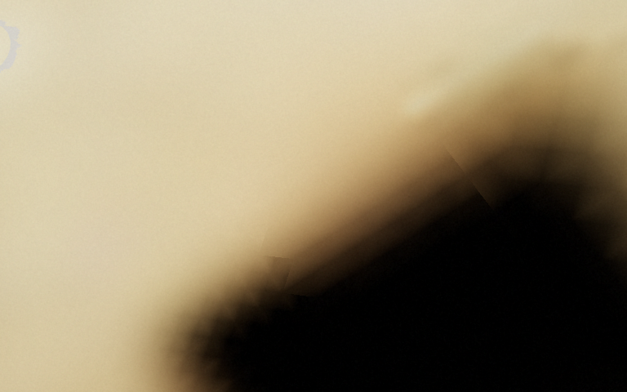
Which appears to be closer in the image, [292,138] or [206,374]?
[206,374]

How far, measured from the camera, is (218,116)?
6.460 ft

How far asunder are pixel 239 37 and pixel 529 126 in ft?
2.012

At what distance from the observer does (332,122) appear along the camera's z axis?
1.926 metres

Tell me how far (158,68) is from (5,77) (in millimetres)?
333

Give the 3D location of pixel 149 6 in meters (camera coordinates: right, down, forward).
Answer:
(-0.345, -0.399, 2.089)

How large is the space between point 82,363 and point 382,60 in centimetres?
81.6

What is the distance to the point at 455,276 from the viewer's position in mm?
1778

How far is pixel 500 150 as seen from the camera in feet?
6.079

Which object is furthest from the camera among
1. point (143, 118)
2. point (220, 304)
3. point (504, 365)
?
point (143, 118)

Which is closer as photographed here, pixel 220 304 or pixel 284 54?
pixel 220 304

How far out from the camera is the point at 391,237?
1823 mm

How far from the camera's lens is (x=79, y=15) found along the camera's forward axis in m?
2.108

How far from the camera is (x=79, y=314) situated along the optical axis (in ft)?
6.100

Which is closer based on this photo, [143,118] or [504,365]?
[504,365]

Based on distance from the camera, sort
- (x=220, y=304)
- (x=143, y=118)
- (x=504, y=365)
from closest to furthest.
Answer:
(x=504, y=365)
(x=220, y=304)
(x=143, y=118)

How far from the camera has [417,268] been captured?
70.63 inches

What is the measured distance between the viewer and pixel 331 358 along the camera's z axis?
1757 millimetres

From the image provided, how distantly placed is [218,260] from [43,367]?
376 millimetres

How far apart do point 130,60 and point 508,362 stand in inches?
38.34

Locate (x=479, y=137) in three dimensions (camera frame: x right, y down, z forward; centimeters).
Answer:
(31.3, -11.0, 186.9)

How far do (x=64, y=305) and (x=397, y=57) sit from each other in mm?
800

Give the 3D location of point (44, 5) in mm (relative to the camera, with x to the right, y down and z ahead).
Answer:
(-579, -410, 2131)
